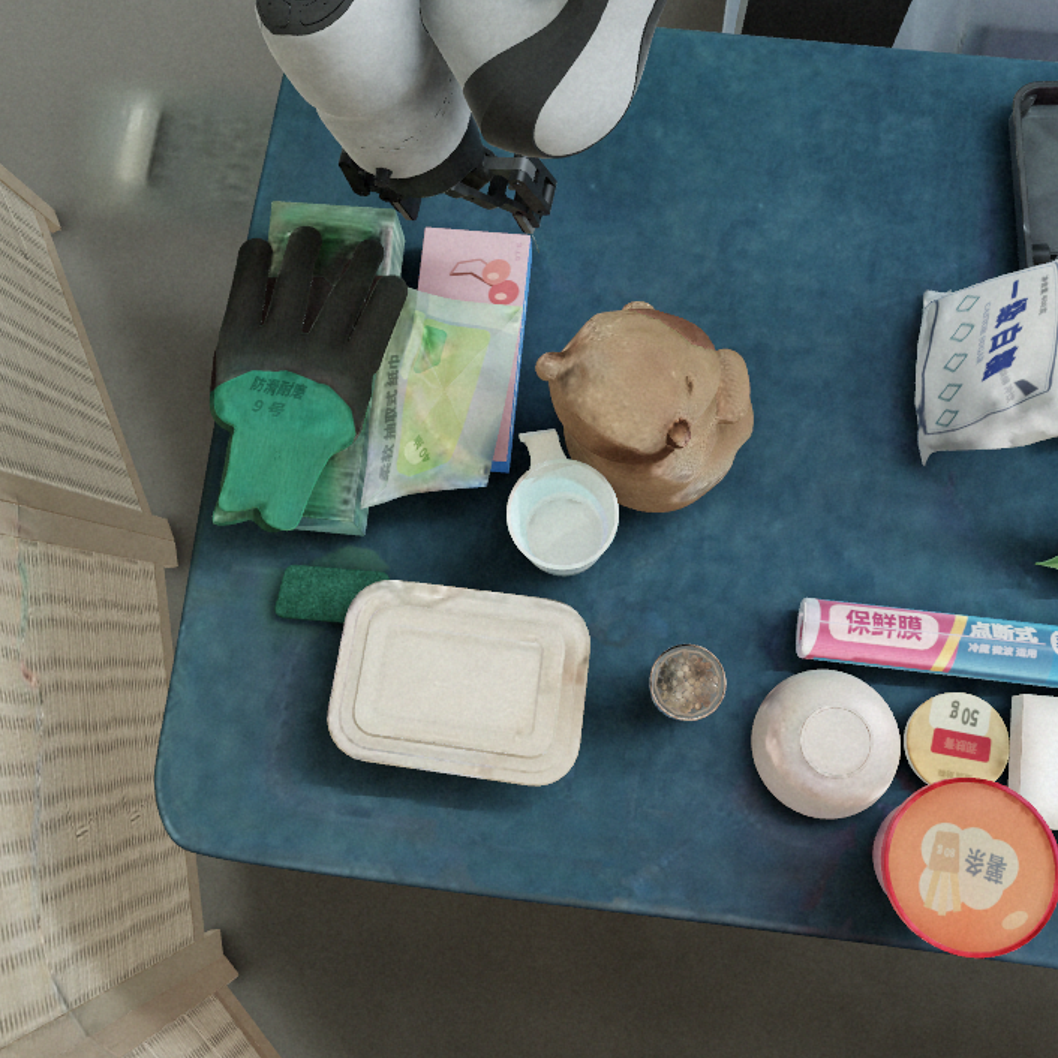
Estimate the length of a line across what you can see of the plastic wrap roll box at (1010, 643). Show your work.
True size ≈ 4.4 cm
Opposite edges: (1006, 681), (1013, 620)
Apparent size = √((1013 − 1006)² + (681 − 620)²) = 61 px
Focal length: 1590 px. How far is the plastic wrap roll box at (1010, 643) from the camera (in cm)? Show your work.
Depth = focal length × true size / apparent size = 1590 × 4.4 / 61 = 114.7 cm
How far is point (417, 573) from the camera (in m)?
1.23
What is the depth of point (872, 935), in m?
1.15
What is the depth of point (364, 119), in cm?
94.0
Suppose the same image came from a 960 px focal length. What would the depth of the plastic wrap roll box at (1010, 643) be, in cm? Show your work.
Depth = focal length × true size / apparent size = 960 × 4.4 / 61 = 69.2 cm
